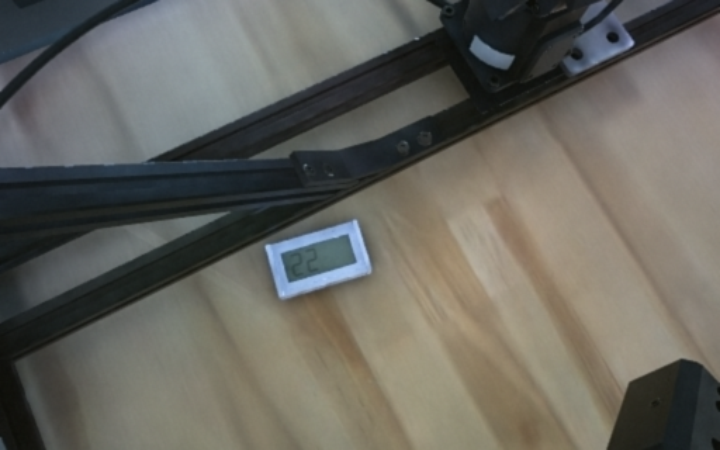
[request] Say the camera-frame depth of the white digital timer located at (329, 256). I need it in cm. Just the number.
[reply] 32.6
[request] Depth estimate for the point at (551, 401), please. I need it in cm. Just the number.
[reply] 32.2
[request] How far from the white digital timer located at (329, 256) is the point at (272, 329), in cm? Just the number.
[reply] 5.7
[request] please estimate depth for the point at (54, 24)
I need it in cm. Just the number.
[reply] 134.9
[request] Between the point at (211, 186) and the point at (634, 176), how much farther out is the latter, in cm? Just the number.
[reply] 11.9
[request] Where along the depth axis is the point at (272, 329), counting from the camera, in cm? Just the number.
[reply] 32.6
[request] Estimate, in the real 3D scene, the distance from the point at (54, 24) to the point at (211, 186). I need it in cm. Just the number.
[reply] 140.4
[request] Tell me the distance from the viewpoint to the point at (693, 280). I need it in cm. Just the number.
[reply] 34.5
